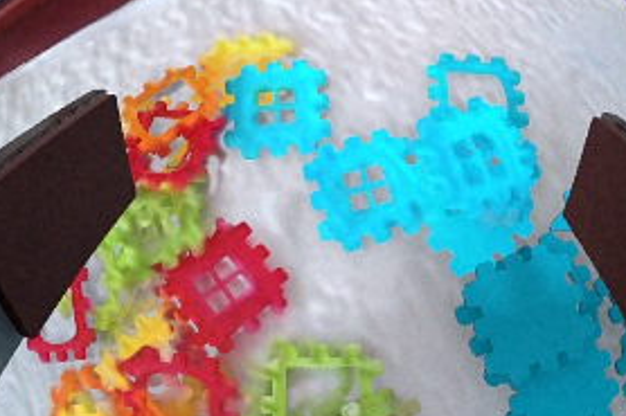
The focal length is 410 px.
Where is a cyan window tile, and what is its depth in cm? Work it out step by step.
Position in the image: (311, 131)
Edge pixels: (223, 113), (328, 104)
Size in the image = √((328 - 223)² + (113 - 104)²) = 105 px
Actual size ≈ 5.5 cm
Distance from the camera = focal length · actual size / size in the image = 410 · 5.5 / 105 = 21.5 cm
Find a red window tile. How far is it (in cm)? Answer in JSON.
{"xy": [251, 304], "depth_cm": 17.7}
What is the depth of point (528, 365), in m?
0.153
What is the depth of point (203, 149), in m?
0.196
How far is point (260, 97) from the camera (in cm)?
21.4
